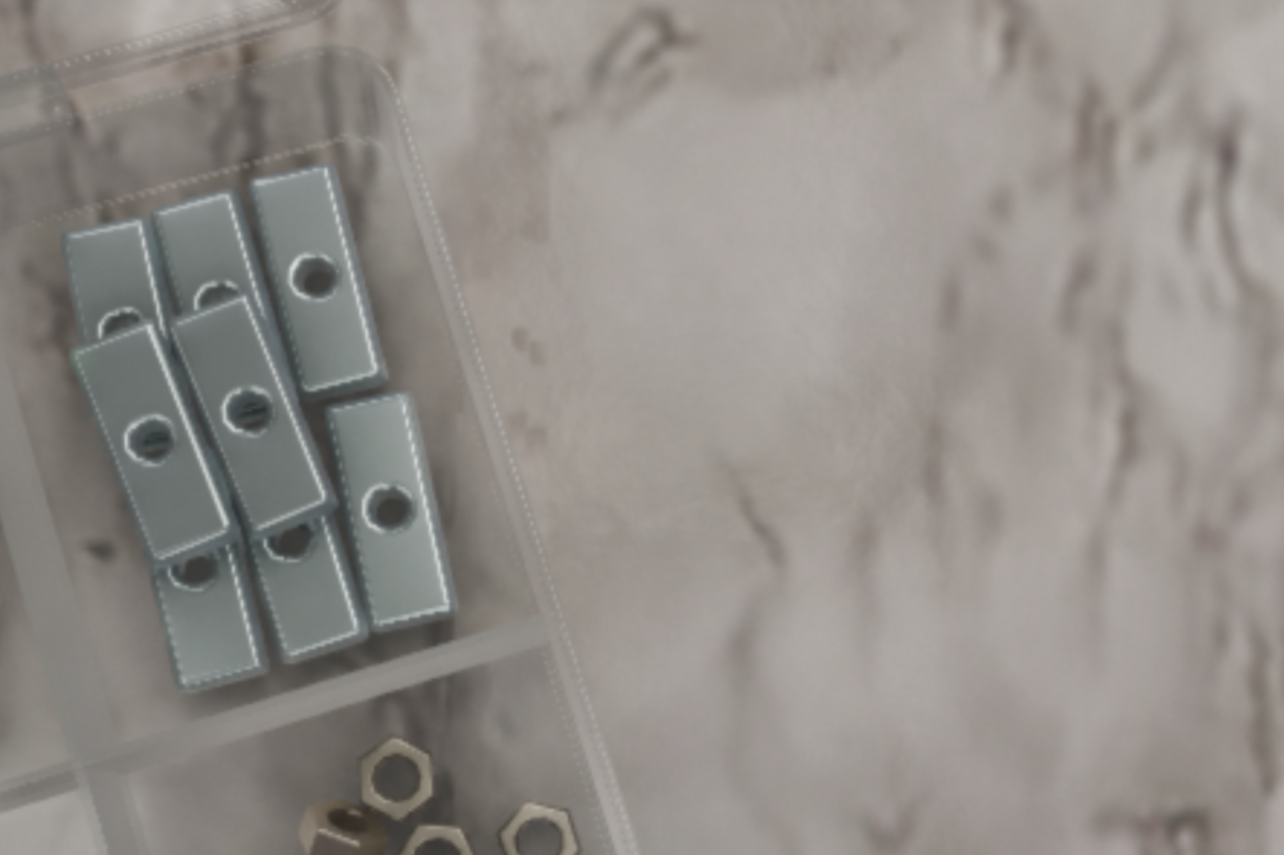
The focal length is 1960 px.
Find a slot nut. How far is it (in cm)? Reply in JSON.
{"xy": [123, 363], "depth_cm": 20.4}
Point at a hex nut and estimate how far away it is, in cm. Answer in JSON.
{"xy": [537, 810], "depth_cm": 20.6}
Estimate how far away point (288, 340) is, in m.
0.210
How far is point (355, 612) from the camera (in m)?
0.207
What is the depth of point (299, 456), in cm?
20.4
